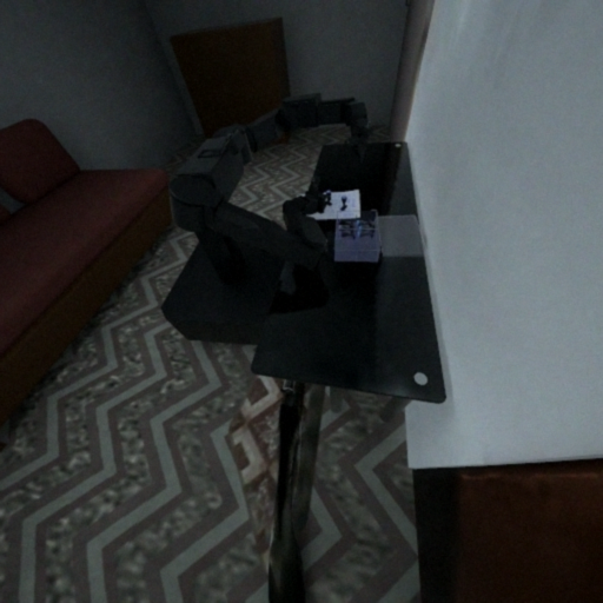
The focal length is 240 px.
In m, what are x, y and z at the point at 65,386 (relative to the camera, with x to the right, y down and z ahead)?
(-1.201, 0.434, 1.198)

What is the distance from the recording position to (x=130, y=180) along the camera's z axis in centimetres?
166.8

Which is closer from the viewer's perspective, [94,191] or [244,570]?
[244,570]

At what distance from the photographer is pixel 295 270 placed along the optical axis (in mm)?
858

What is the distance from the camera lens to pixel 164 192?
5.865ft

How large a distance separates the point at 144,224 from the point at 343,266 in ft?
4.969

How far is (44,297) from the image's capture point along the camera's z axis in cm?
113.3

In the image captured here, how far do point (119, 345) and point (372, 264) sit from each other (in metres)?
1.407

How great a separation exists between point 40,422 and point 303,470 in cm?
124.9

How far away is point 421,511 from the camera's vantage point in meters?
0.741

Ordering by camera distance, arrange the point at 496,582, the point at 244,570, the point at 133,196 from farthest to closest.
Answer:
the point at 133,196, the point at 244,570, the point at 496,582

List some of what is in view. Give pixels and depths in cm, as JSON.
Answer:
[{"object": "clear plastic stamp organiser box", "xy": [364, 243], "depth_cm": 90.1}, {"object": "clear plastic lid", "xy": [396, 236], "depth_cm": 89.9}]

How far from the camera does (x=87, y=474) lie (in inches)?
37.67

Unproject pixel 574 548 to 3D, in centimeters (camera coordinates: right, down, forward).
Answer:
(31.9, 28.9, 27.5)

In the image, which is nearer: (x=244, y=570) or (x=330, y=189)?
(x=244, y=570)

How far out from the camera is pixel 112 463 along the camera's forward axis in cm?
97.0

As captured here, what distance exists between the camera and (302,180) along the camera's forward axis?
86.70 inches

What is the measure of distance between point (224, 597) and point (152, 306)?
1335 mm
